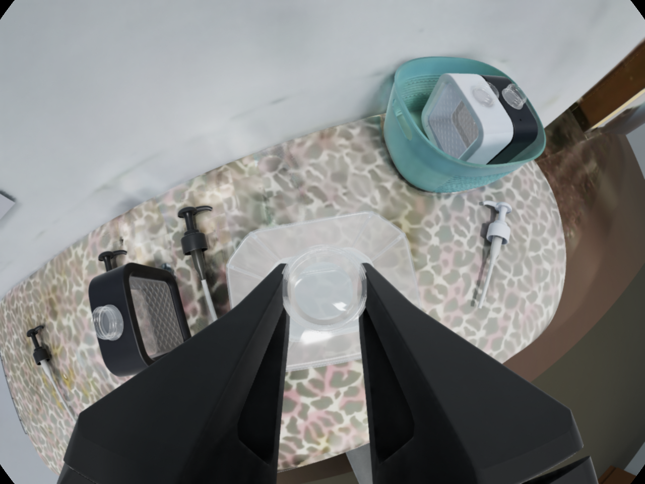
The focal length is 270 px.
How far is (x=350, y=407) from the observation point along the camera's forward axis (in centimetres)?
26.6

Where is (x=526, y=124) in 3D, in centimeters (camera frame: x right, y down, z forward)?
(23.5, -13.5, 22.8)

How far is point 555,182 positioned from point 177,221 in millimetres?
1632

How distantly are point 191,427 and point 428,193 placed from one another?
34.2 cm

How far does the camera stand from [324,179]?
319mm

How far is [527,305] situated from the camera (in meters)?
0.293

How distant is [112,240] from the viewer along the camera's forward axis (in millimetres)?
295

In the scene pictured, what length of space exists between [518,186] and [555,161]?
1292 mm

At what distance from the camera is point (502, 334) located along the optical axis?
0.285m

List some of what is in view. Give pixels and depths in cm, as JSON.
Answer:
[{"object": "black square dispenser", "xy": [132, 341], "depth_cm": 17.3}]

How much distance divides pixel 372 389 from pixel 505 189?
1.249ft

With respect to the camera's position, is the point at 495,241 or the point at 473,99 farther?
the point at 495,241

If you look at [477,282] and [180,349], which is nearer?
[180,349]

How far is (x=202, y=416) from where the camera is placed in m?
0.026

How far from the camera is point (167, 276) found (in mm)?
268

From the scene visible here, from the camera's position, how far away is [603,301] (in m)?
0.921

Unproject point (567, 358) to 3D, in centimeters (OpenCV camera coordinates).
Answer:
(123.9, 58.8, 87.5)

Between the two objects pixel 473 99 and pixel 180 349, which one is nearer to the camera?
pixel 180 349
